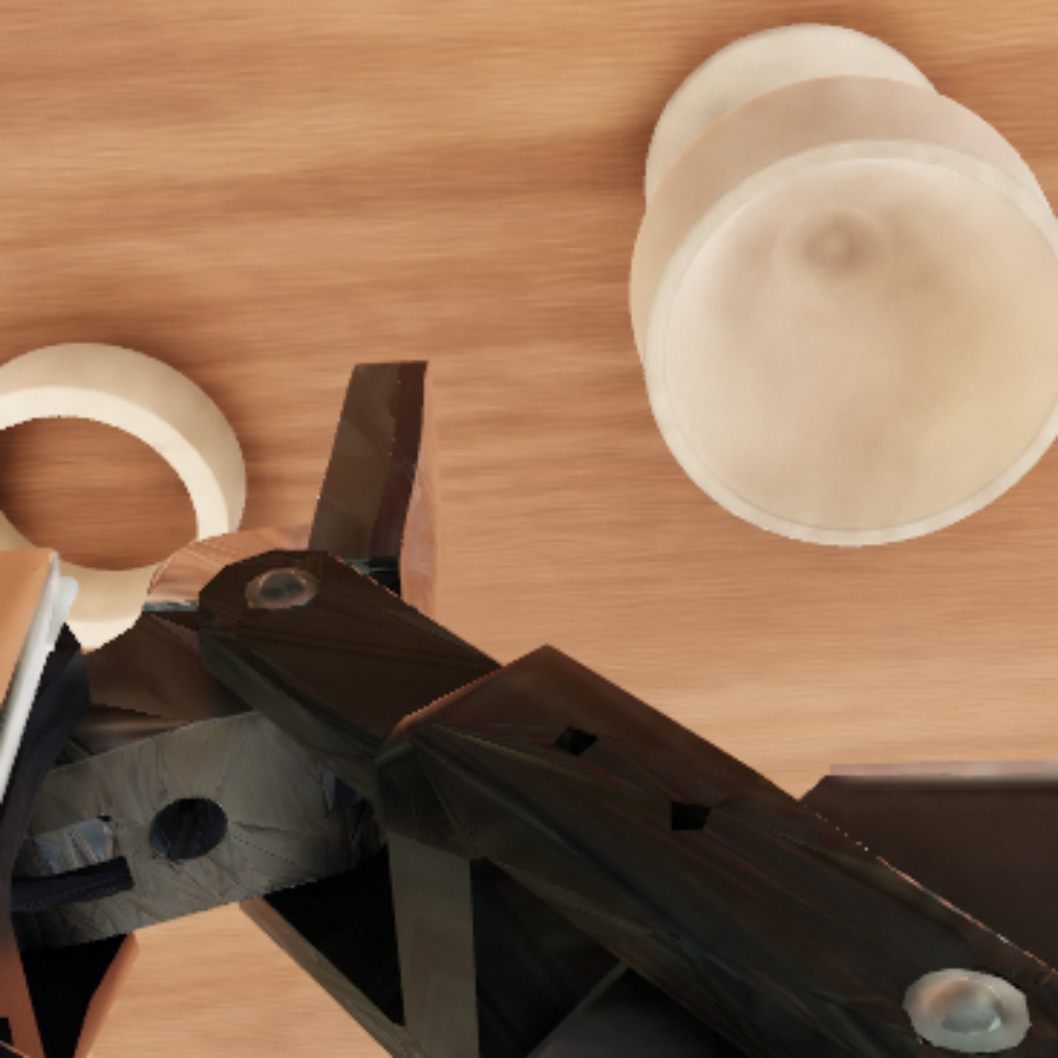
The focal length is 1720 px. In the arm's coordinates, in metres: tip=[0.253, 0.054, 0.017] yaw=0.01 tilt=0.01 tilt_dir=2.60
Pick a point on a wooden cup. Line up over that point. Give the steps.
Wooden cup: pixel (840, 229)
Where the gripper would land: (818, 255)
Gap right in the picture ~ 0.002 m
Gap up in the picture ~ 0.003 m
Picture right, in the arm's axes = (cos(yaw), sin(yaw)) = (cos(0.01), sin(0.01)) = (1.000, 0.010)
Picture up, in the arm's axes = (-sin(yaw), cos(yaw)) = (-0.010, 1.000)
Move = gap right * picture right + gap up * picture up = 0.002 * (1.000, 0.010) + 0.003 * (-0.010, 1.000) = (0.002, 0.003) m
Target = tip + move = (0.253, 0.054) + (0.002, 0.003) = (0.255, 0.057) m
Distance to move = sqrt(0.002**2 + 0.003**2) = 0.004 m
Lined up before moving (within 0.02 m)? 0.004 < 0.02, so yes
